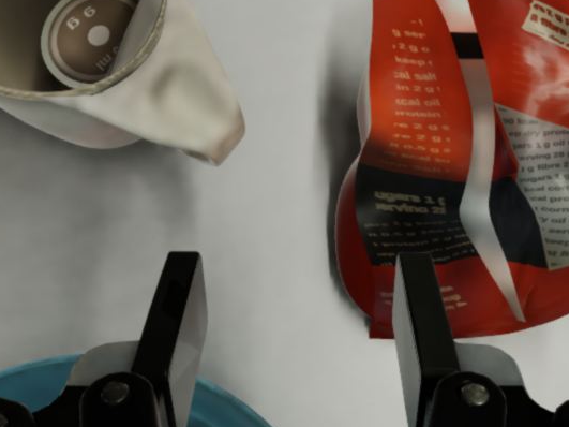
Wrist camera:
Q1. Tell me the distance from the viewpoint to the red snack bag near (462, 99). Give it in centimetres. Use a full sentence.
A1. From the lens, the red snack bag near (462, 99) is about 25.8 cm away.

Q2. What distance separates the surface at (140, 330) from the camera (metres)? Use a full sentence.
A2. From where the picture was taken, the surface at (140, 330) is about 0.313 m away.

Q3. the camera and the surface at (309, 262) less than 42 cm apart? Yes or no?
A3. Yes.

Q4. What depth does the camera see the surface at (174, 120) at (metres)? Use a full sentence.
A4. Measured from the camera, the surface at (174, 120) is 0.238 m away.

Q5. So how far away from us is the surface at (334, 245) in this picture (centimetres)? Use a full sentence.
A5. The distance between the lens and the surface at (334, 245) is 32.2 cm.

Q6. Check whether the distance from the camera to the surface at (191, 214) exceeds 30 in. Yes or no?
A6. No.

